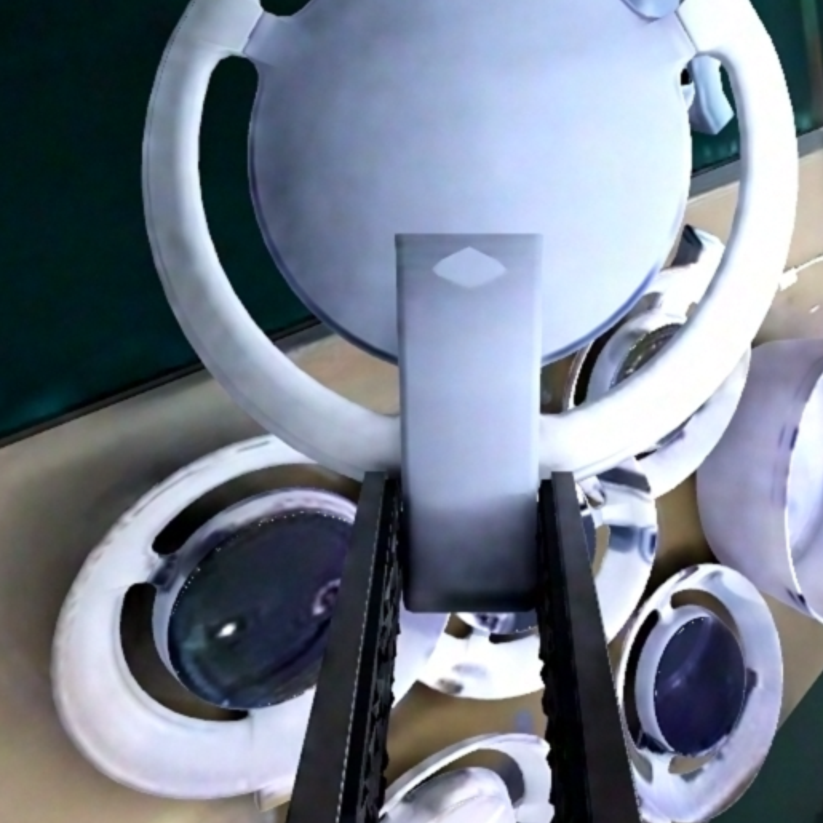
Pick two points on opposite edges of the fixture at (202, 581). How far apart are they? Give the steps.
Actual size ≈ 12.2 cm
Endpoints: (154, 795), (234, 442)
Apparent size = sqrt((234 - 154)^2 + (795 - 442)^2) = 362 px
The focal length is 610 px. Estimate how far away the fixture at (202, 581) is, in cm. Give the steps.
Depth = focal length * actual size / apparent size = 610 * 12.2 / 362 = 20.6 cm
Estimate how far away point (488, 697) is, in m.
0.28
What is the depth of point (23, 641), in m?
0.20
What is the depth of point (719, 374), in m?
0.12
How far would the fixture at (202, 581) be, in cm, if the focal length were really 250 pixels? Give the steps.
Depth = focal length * actual size / apparent size = 250 * 12.2 / 362 = 8.4 cm
